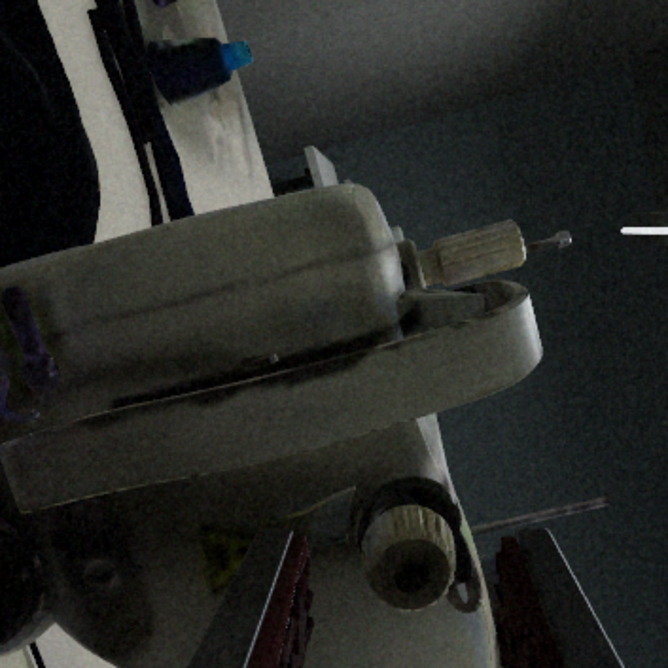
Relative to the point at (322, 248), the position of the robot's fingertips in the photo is lower.
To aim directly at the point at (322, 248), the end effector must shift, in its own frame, up.
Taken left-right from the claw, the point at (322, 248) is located 0.015m left.
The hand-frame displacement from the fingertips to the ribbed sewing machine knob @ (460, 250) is 0.015m right, 0.048m up and 0.066m forward.
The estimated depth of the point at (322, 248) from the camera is 0.099m.
